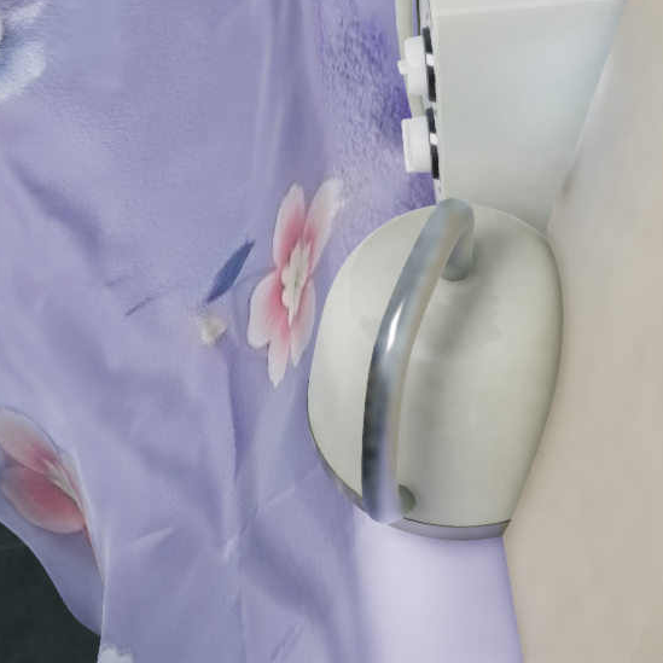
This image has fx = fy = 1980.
Q1. Measure the width of the cream kettle from the image.
A1. 150 mm

